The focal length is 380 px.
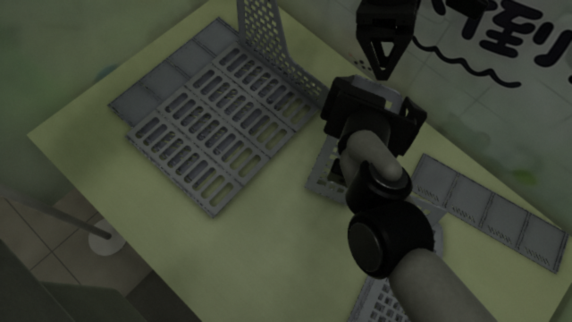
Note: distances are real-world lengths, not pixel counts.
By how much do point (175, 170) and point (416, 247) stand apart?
1.703ft

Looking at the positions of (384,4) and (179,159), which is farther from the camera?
(179,159)

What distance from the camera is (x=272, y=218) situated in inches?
28.59

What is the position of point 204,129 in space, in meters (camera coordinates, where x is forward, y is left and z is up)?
(0.770, 0.167, 0.065)

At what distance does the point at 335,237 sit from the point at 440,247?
0.199 m

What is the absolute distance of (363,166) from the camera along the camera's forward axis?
390 millimetres

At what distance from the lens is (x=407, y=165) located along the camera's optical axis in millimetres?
784

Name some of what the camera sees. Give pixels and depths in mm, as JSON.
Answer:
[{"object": "grey slotted panel", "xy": [188, 88], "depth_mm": 803}]

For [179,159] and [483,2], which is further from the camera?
[179,159]

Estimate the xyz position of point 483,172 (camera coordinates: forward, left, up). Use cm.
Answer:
(79.1, -41.3, -2.3)

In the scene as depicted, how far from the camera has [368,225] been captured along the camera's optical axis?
1.125 ft

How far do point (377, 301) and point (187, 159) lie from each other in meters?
0.445

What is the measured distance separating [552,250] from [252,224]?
590mm

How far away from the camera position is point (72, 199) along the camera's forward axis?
1448 mm

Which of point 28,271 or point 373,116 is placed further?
point 373,116

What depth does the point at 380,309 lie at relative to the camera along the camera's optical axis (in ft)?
2.238

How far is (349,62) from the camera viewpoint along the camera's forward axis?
86.5 cm

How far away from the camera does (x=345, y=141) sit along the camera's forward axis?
1.461 feet
